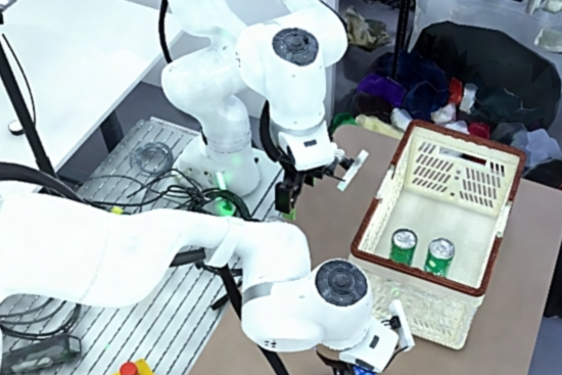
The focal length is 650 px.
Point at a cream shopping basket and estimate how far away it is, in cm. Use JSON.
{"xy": [407, 206], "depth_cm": 150.2}
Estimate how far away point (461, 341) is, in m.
1.279
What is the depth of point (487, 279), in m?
1.148
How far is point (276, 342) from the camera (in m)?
0.872
